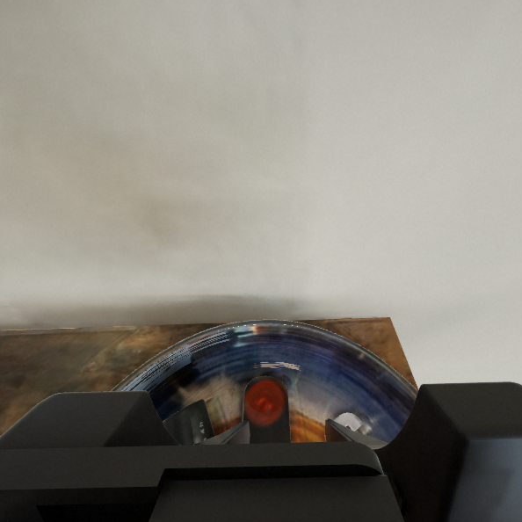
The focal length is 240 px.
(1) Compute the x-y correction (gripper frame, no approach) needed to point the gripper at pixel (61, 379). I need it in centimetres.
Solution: 19.1cm to the left; 2.5cm down
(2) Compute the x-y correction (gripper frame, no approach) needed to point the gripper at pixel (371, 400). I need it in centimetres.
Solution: 7.1cm to the right; 3.8cm down
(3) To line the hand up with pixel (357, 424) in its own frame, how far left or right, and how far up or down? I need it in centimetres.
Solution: 5.7cm to the right; 5.0cm down
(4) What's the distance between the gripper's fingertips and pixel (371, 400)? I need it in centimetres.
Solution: 9.7cm
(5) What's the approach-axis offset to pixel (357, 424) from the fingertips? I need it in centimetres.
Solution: 4.3cm
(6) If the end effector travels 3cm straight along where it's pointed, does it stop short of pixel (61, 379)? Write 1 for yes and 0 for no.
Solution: 1
